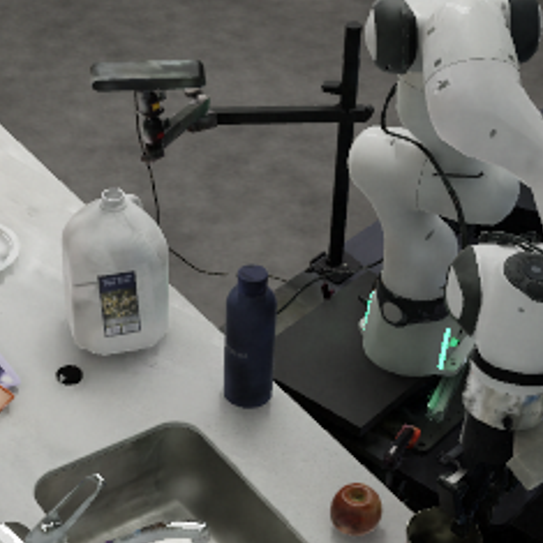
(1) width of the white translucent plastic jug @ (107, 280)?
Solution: 0.16 meters.
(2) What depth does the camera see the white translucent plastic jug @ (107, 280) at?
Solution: 1.96 meters.
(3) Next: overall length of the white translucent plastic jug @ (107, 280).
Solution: 0.25 meters.
